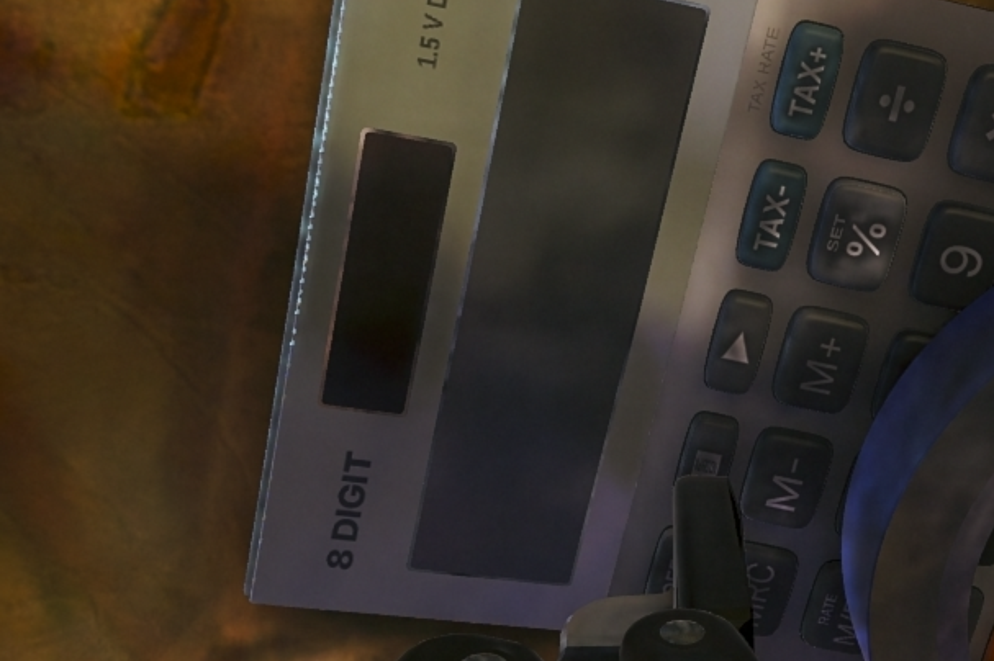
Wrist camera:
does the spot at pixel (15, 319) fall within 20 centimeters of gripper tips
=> Yes
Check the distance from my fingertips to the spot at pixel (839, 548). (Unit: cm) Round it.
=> 2 centimeters
